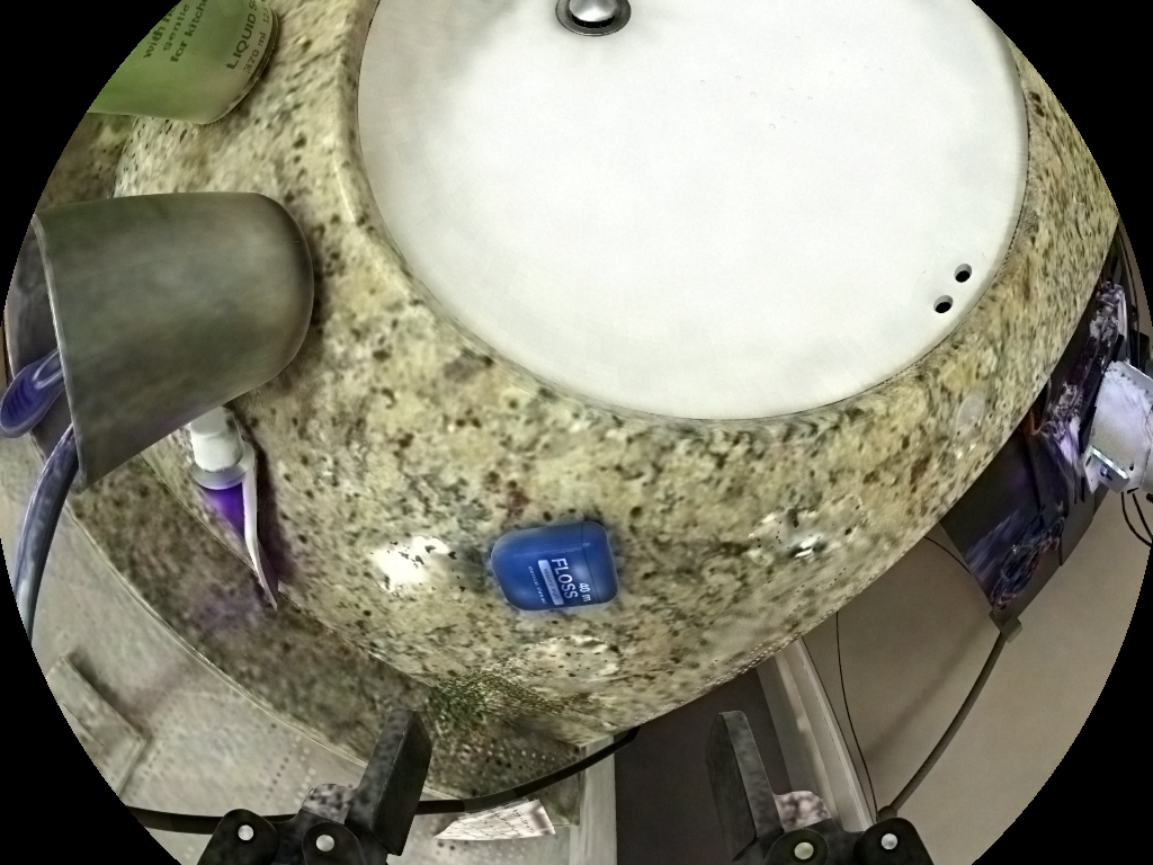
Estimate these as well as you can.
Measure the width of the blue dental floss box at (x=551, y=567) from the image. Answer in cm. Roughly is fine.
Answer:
Approx. 5 cm
